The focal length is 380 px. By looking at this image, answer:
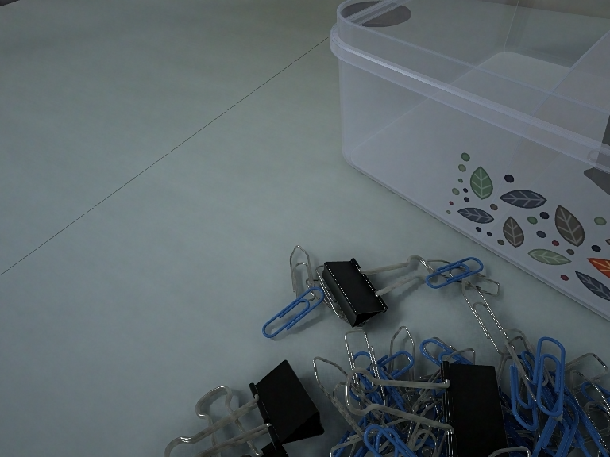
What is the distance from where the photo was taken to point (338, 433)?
12.0 cm

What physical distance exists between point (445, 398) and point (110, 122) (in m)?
0.248

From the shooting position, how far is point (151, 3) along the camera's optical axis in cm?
40.3

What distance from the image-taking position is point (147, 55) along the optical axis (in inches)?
12.43

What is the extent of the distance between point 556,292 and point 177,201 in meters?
0.175

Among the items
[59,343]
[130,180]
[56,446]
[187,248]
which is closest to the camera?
[56,446]

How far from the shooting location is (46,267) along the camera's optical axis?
0.559ft

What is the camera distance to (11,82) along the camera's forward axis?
0.295m

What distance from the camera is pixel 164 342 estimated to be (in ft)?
0.472

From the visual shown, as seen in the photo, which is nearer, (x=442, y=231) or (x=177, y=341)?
(x=177, y=341)

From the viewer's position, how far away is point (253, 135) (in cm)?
23.2

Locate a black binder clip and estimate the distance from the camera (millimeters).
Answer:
[276,401], 116 millimeters

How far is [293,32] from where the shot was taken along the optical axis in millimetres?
334

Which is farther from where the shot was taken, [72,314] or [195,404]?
[72,314]

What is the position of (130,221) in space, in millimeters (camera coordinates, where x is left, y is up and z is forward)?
(86, 3, 187)

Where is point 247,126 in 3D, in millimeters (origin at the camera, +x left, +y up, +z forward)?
(36, 64, 239)

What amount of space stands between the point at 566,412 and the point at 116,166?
0.231 metres
